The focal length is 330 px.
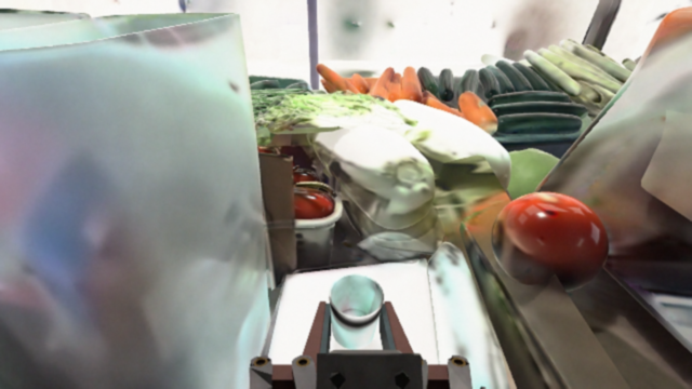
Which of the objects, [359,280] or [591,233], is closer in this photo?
[591,233]

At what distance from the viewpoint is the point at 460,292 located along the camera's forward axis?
23.6cm

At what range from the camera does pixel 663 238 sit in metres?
0.16

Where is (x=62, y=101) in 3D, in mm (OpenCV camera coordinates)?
(-71, -23, 83)

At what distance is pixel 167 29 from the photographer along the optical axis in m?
0.12

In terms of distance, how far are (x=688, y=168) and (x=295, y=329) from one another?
0.23 metres

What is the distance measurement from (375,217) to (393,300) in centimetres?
7.7

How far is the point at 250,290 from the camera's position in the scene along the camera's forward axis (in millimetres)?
223

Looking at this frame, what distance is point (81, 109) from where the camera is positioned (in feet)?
0.29

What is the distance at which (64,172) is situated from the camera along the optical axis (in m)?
0.09

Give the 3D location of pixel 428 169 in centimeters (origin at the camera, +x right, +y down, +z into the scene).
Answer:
(7.4, -2.3, 29.6)

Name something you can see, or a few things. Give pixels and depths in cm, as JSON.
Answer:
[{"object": "napa cabbage", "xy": [404, 192], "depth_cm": 28.2}, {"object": "small white cup", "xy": [363, 312], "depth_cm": 22.8}, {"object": "red tomato", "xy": [544, 218], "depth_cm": 18.2}]

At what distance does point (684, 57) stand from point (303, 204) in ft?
0.86

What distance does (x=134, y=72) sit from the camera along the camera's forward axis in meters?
0.10

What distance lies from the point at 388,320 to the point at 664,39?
7.80 inches

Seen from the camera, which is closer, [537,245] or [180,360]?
[180,360]

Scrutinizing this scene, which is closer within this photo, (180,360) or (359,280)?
(180,360)

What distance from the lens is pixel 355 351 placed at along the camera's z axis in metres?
0.10
